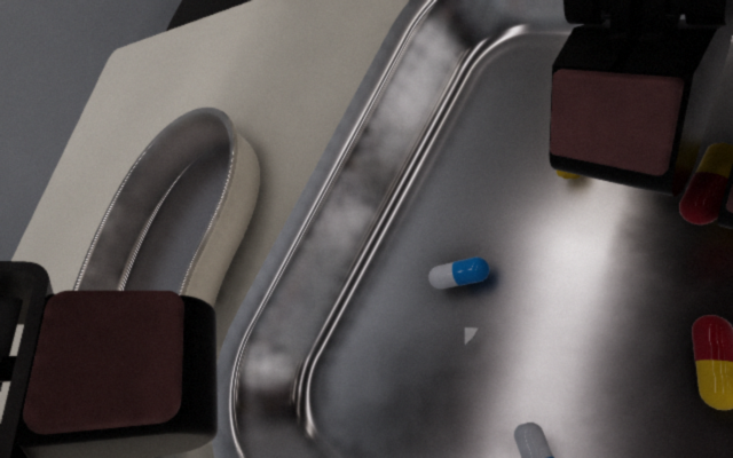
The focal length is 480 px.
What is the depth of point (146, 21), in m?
1.402
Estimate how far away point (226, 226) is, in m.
0.217
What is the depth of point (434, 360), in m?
0.147
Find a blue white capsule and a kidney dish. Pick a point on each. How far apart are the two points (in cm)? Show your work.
Blue white capsule: pixel (470, 267), depth: about 14.1 cm
Kidney dish: pixel (170, 229), depth: about 27.3 cm
Offset in the image plane: about 14.4 cm
Depth offset = 27.3 - 14.1 = 13.2 cm
Distance = sqrt(offset in the image plane^2 + depth offset^2) = sqrt(14.4^2 + 13.2^2) = 19.5 cm
